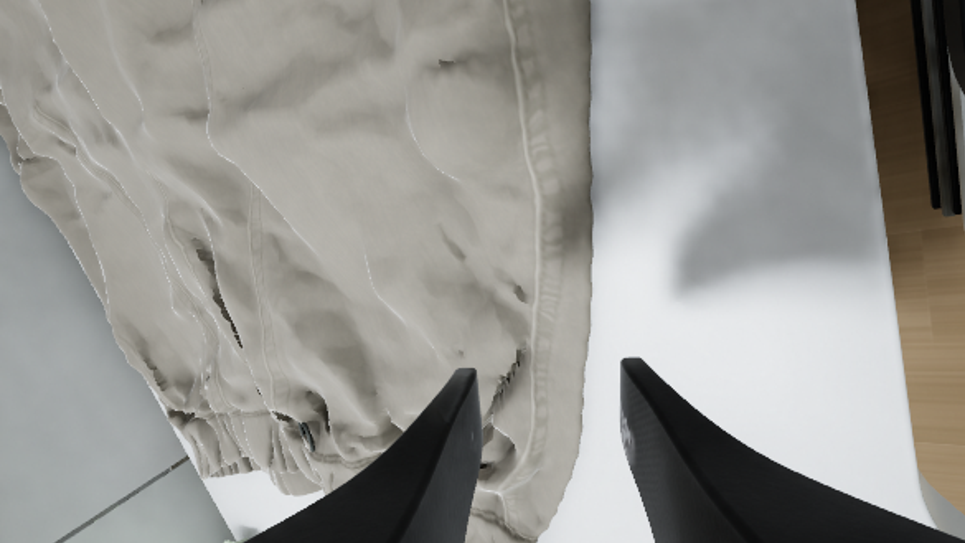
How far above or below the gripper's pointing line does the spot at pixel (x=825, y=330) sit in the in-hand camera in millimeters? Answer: 12 millimeters up
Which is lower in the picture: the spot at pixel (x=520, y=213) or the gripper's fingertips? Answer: the gripper's fingertips
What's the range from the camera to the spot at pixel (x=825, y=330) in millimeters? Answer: about 122 millimeters
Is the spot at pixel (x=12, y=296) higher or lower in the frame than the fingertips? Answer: higher
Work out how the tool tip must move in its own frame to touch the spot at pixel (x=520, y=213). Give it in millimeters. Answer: 8 millimeters left; 37 millimeters up; 44 millimeters forward
